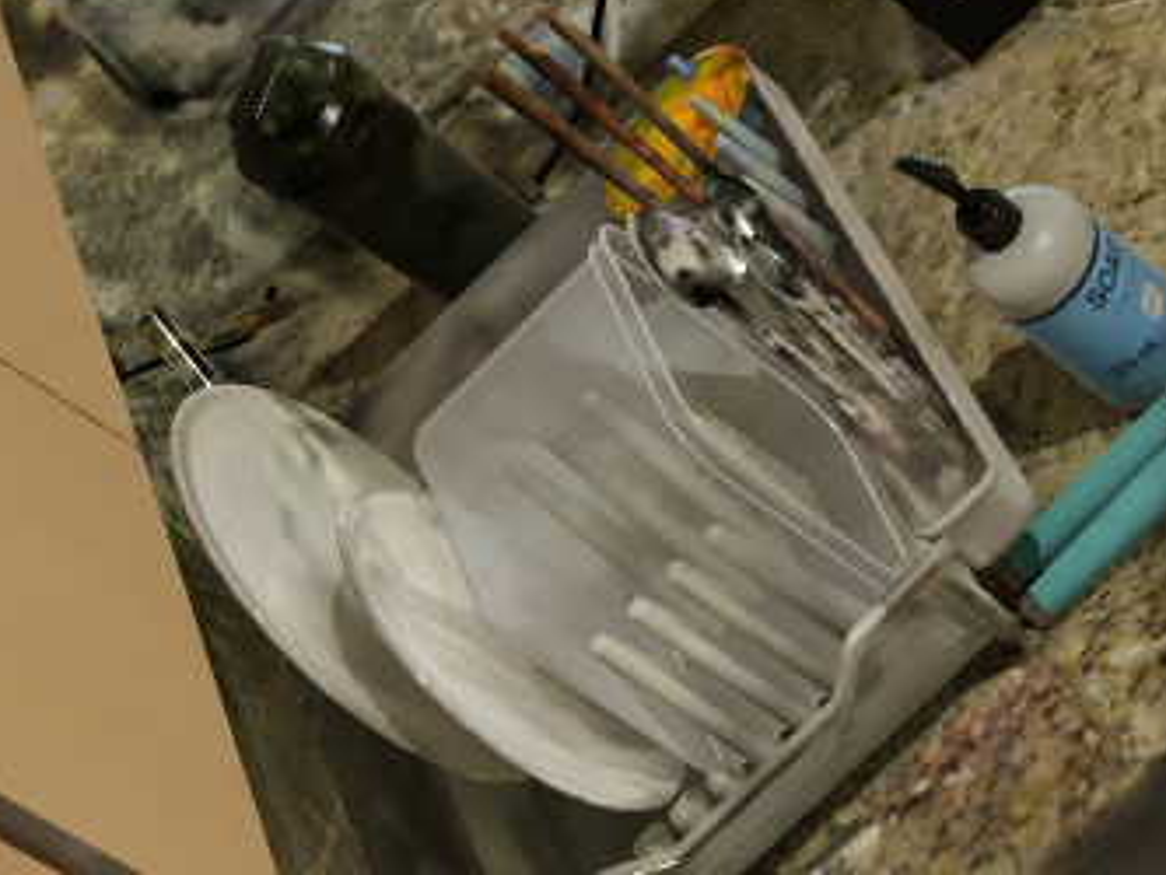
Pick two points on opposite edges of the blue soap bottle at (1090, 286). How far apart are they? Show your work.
Real span ~ 6.6 cm
Edges: (1040, 347), (1127, 242)
Span in the image = sqrt((1127 - 1040)**2 + (347 - 242)**2) = 136 px
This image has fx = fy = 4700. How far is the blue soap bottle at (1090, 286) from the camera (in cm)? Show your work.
Depth = focal length * real span / span in the image = 4700 * 6.6 / 136 = 228.1 cm
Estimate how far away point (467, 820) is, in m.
2.351
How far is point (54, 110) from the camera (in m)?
2.903
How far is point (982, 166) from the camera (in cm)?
249.7
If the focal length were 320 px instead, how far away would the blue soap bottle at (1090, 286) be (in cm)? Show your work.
Depth = focal length * real span / span in the image = 320 * 6.6 / 136 = 15.5 cm
